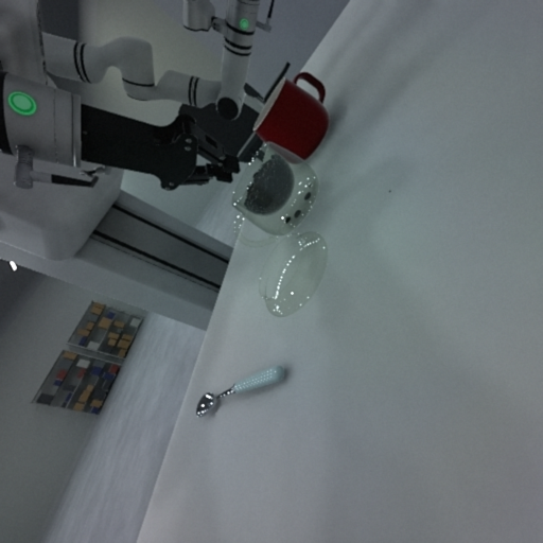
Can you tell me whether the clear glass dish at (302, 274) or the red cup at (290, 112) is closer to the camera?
the clear glass dish
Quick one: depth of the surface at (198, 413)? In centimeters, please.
around 29.8 cm
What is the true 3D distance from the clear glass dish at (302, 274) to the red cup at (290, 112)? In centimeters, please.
around 24.3 cm
